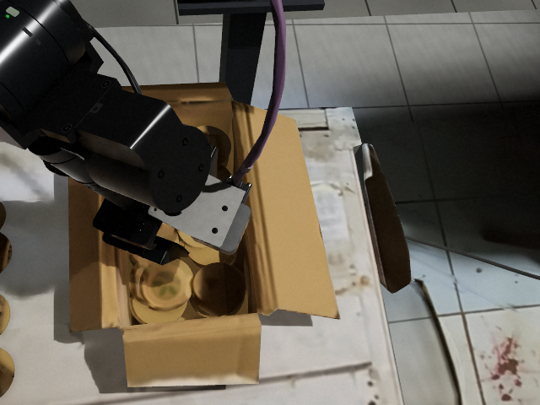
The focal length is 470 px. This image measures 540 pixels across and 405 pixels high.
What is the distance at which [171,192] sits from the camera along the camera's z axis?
296 mm

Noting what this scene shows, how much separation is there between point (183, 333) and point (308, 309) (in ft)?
0.41

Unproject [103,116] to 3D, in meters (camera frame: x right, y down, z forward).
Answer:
(-0.098, -0.050, 0.279)

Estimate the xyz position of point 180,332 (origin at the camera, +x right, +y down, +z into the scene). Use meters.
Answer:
(-0.080, 0.117, 0.425)

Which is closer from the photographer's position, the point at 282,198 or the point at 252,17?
the point at 282,198

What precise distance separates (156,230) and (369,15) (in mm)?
1324

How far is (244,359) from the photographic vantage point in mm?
439

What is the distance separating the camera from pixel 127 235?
0.40 metres

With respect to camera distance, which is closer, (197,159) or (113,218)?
(197,159)

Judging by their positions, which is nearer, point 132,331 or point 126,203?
point 126,203

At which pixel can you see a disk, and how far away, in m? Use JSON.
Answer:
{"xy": [135, 283], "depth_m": 0.482}

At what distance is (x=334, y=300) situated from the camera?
494 millimetres

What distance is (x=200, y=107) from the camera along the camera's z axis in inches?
20.80

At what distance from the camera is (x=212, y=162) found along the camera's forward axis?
437mm

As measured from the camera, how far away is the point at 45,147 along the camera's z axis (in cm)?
31.7

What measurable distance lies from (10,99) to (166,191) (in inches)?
3.92

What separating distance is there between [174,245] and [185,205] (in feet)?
0.39

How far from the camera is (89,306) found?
43.6 centimetres
